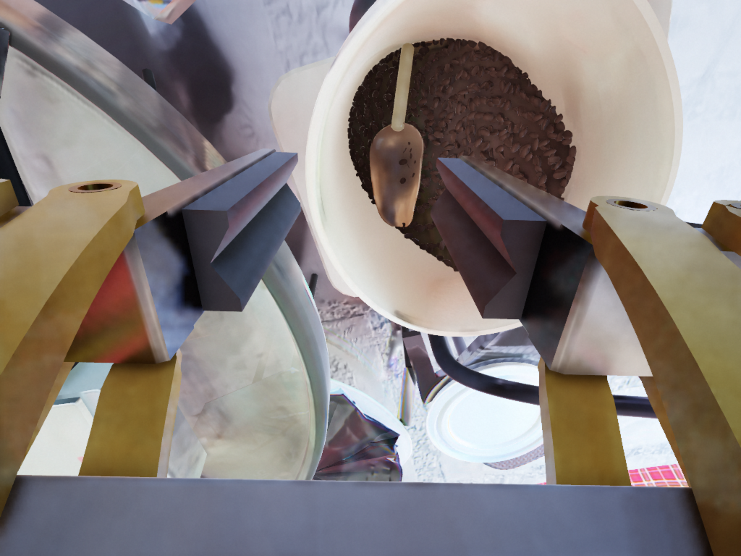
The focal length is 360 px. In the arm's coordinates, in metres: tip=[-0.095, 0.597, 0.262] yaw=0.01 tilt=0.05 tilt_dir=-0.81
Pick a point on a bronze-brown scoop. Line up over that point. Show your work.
Bronze-brown scoop: at (384, 179)
Going straight down, the gripper lands at: (359, 108)
Offset right in the image ≈ 0.029 m
Offset up in the image ≈ -0.069 m
Image right, in the arm's axes = (cos(yaw), sin(yaw)) = (cos(0.01), sin(0.01)) = (1.000, 0.010)
Image up, in the arm's axes = (-sin(yaw), cos(yaw)) = (-0.010, 1.000)
Move = offset right × image right + offset up × image up = 0.029 × (1.000, 0.010) + (-0.069) × (-0.010, 1.000) = (0.030, -0.069) m
New position = tip + move = (-0.095, 0.597) + (0.030, -0.069) = (-0.065, 0.528) m
Distance to move = √(0.030² + (-0.069)²) = 0.075 m
Lined up before the move (within 0.02 m)? 0.075 ≥ 0.02, so no
